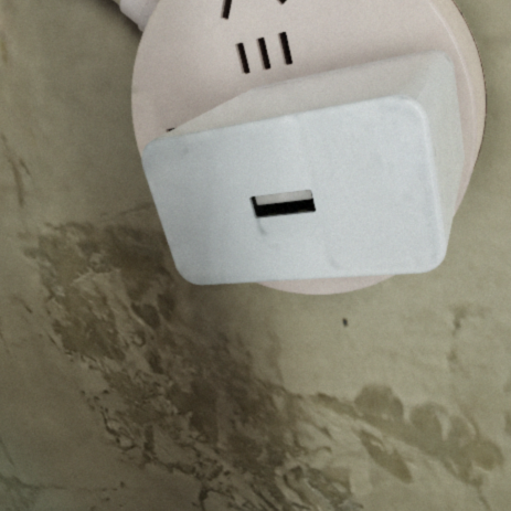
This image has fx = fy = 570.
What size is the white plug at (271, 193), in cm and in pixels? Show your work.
Real size ~ 6.4 cm
Edges: (160, 218), (464, 152)
Size in pixels = sqrt((464 - 160)**2 + (218 - 152)**2) = 311 px
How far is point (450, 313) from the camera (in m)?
0.19
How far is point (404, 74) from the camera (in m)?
0.10
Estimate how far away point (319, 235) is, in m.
0.10
